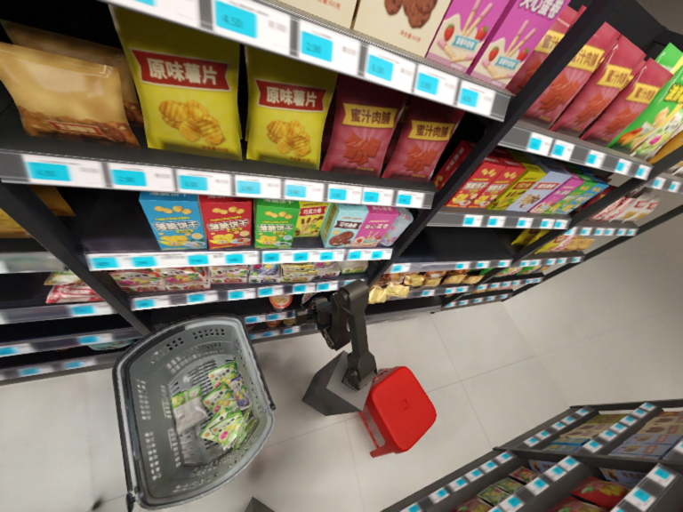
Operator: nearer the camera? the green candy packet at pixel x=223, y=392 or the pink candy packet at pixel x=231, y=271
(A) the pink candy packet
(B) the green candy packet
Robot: A
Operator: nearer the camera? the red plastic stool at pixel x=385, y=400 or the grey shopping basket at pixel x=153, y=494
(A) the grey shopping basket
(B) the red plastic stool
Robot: A
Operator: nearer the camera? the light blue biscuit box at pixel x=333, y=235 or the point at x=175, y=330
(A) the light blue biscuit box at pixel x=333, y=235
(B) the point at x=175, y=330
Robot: A
